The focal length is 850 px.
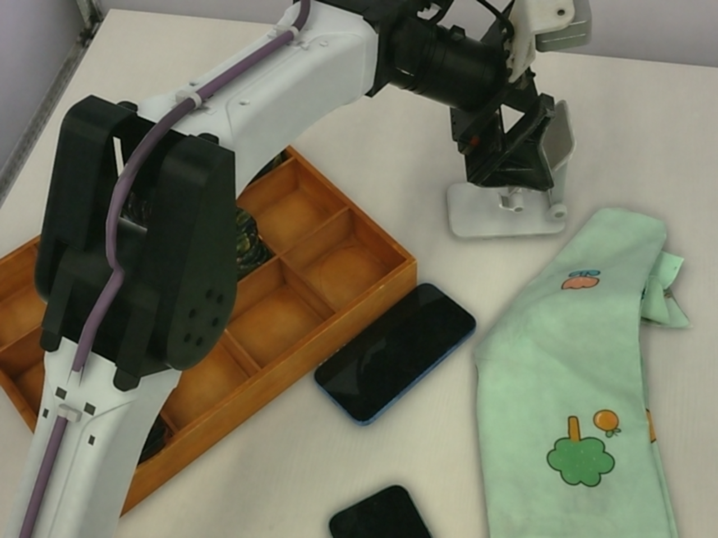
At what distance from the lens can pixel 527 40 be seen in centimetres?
62.2

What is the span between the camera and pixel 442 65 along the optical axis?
65.9cm

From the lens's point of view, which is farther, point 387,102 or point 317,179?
point 387,102

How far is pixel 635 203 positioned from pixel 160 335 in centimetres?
57.0

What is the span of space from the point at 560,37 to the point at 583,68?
1.175ft

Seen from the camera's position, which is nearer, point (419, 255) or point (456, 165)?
point (419, 255)

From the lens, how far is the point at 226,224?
444 mm

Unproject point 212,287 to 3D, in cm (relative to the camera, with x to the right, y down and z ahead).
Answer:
(-7.8, 1.0, 45.7)

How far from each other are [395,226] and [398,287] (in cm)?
9.4

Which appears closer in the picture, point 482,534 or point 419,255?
point 482,534

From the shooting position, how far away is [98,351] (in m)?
0.459

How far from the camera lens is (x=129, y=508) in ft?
2.286

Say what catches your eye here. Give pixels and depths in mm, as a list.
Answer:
- green cloth [569,395]: 729 mm

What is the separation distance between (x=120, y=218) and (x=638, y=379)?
17.50 inches

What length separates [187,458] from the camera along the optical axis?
2.329 feet

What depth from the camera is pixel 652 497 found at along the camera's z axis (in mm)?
673

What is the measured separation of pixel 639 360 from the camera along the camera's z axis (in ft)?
2.295

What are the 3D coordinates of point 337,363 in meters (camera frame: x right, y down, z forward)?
(-0.019, 0.084, 0.758)
